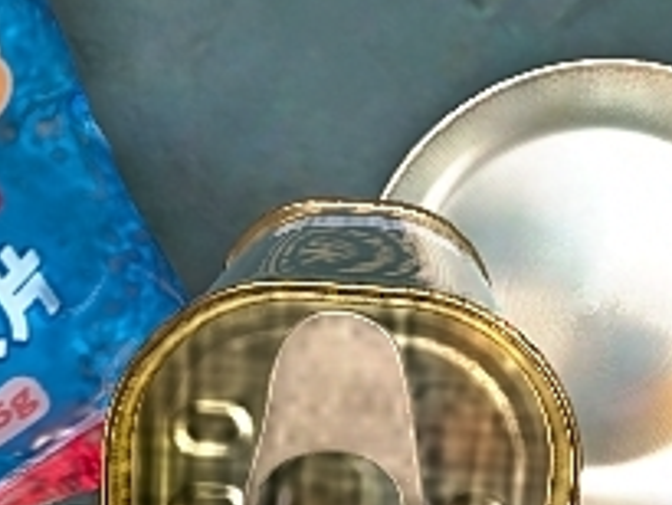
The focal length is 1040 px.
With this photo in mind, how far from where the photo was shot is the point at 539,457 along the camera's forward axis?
0.116 m

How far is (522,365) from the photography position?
11.4 centimetres

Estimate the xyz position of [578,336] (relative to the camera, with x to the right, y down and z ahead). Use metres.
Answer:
(0.072, 0.025, 0.304)

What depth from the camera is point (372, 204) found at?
0.196 metres

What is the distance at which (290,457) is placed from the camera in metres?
0.115

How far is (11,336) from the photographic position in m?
0.268

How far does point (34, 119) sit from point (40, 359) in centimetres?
6.6

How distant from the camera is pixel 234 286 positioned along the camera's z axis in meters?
0.111

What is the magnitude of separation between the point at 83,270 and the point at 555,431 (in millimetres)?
185

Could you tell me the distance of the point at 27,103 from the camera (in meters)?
0.283

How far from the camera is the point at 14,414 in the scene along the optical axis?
27.7 cm

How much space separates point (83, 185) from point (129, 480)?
7.13 inches

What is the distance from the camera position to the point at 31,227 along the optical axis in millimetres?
275

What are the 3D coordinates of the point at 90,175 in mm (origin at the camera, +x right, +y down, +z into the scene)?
(-68, -21, 291)

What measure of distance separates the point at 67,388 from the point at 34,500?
0.053 metres

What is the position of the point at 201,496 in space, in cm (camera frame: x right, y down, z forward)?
(-1.5, 2.8, 11.9)
